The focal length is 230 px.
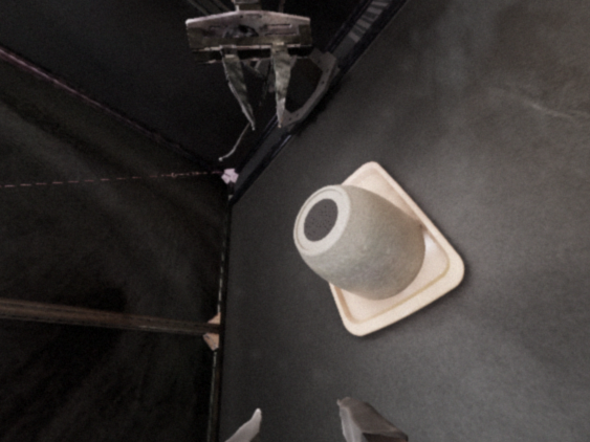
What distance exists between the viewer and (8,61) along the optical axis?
0.58 m

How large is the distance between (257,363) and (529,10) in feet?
2.02

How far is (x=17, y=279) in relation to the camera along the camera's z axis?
35.9 centimetres

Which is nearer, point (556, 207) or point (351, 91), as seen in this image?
point (556, 207)

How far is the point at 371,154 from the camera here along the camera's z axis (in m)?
0.38

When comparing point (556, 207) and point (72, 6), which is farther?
point (72, 6)

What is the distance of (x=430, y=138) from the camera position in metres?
0.30

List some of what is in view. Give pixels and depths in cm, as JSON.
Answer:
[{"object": "deep round container", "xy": [346, 242], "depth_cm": 20.2}, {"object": "tray", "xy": [369, 318], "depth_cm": 25.7}]

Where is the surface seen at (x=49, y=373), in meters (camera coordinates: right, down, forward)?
(-0.343, 0.214, 0.321)

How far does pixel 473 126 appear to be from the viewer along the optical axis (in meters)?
0.26

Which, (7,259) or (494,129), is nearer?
(494,129)

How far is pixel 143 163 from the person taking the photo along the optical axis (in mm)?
671

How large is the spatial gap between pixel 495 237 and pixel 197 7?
0.68m

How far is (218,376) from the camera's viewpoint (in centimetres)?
43.3

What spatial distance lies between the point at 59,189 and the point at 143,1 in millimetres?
498

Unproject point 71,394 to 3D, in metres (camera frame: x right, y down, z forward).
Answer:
(-0.314, 0.245, 0.321)

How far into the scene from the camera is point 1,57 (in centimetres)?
57.3

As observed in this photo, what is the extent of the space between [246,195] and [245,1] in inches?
20.23
